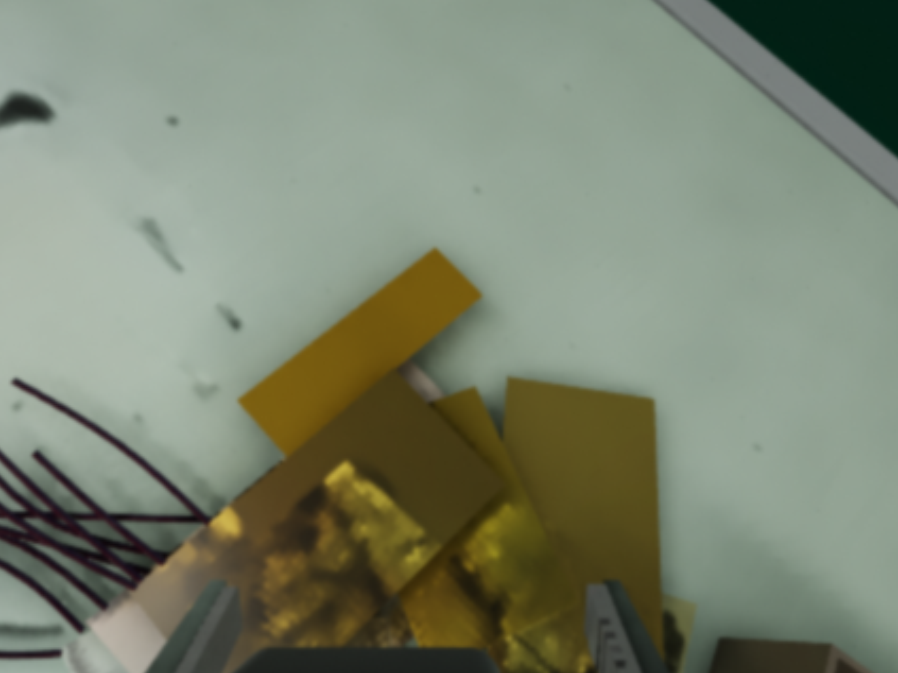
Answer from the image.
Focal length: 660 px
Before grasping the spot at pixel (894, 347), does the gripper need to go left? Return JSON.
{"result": false}
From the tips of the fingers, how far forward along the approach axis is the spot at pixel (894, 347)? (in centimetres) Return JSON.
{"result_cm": 13.8}
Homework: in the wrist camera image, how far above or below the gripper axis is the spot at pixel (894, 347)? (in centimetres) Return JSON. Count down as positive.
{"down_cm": -2.6}
